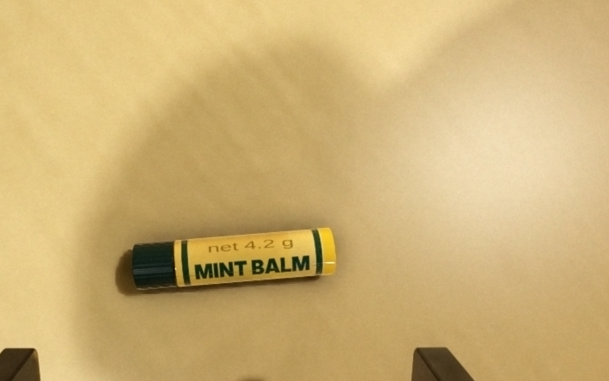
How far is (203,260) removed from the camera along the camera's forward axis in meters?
0.175

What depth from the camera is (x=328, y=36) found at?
0.212 meters

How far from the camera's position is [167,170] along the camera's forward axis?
0.640 ft

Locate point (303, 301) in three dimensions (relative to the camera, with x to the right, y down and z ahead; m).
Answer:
(-0.001, 0.040, 0.194)

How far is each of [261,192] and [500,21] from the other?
0.112 m

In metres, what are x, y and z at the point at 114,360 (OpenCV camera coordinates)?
(-0.067, 0.060, 0.181)

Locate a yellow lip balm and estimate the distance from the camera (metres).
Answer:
(202, 257), 0.175 metres

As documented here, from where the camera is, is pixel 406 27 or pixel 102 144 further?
pixel 406 27

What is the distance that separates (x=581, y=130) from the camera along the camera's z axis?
21.8 centimetres

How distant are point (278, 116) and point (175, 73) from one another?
4.2 centimetres

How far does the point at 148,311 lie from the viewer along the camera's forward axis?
18.6cm

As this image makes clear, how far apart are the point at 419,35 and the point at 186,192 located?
10.6 cm

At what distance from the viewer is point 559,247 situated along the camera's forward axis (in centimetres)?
21.0

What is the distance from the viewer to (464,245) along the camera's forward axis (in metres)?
0.205

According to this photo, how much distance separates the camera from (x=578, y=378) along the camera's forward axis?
0.202 m

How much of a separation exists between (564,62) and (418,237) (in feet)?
0.288

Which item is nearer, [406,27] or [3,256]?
[3,256]
